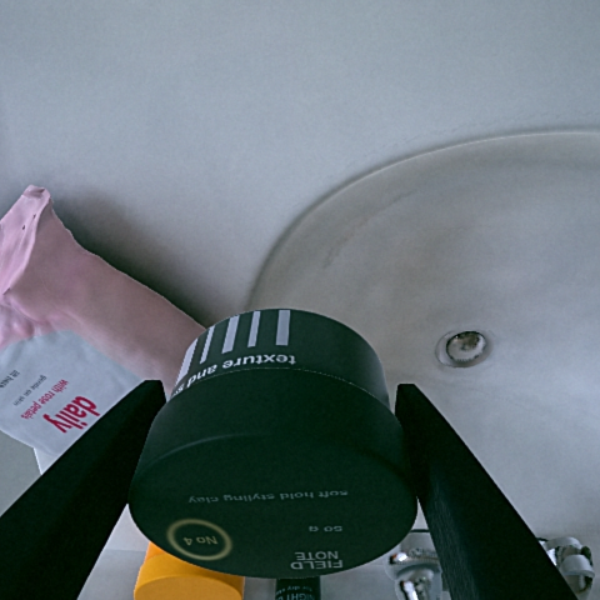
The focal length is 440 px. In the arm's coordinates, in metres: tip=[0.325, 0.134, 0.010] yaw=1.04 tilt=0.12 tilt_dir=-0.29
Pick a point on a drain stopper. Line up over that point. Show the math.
Drain stopper: pixel (474, 346)
Spot straight below the gripper: (283, 376)
Offset right in the image ≈ 0.160 m
Offset up in the image ≈ -0.166 m, ignoring height (the point only appears above the landing spot because of the viewpoint)
Image right, in the arm's axes = (cos(yaw), sin(yaw)) = (cos(1.04), sin(1.04)) = (0.506, 0.862)
Image up, in the arm's axes = (-sin(yaw), cos(yaw)) = (-0.862, 0.506)
Move = offset right * image right + offset up * image up = 0.160 * (0.506, 0.862) + (-0.166) * (-0.862, 0.506) = (0.224, 0.054) m
Goal = tip + move = (0.325, 0.134) + (0.224, 0.054) = (0.549, 0.188) m
Length of the move = sqrt(0.224^2 + 0.054^2) = 0.230 m
Lined up before moving (within 0.02 m)? 0.230 >= 0.02, so no
